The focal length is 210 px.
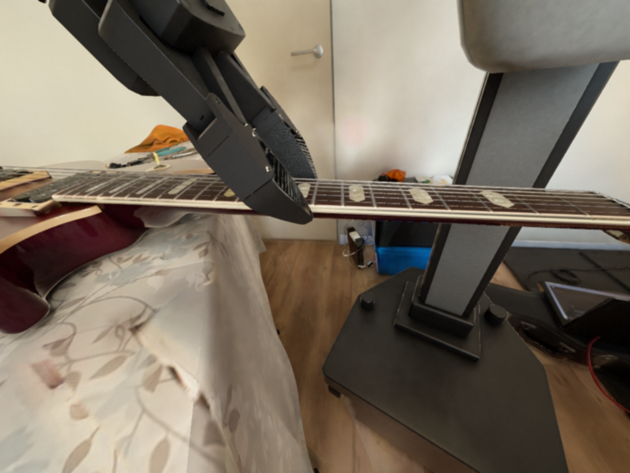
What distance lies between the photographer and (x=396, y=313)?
2.588ft

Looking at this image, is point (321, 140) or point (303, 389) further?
point (321, 140)

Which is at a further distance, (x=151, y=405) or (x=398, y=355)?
(x=398, y=355)

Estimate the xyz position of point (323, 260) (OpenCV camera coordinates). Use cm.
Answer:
(6.0, 17.6, 149.0)

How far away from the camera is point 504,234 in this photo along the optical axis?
458mm

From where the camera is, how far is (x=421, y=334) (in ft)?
2.263

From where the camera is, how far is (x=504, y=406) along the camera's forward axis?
544mm

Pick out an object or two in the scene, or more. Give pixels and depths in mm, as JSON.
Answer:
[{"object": "orange cloth", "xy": [162, 140], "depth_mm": 706}, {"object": "black open laptop", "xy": [575, 301], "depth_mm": 879}, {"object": "dark mat", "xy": [596, 257], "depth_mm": 1231}]

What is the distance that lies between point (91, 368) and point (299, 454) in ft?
1.064

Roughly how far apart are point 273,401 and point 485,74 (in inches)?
23.56

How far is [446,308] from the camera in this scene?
0.655 meters

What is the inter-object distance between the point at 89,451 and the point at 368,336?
2.438 feet

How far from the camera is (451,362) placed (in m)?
0.638

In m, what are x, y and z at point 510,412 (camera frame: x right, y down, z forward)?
(0.508, 0.455, 0.534)

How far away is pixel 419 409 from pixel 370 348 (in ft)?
0.624

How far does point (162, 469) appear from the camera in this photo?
90mm

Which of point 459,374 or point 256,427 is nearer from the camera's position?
point 256,427

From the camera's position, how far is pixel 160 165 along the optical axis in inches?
10.35
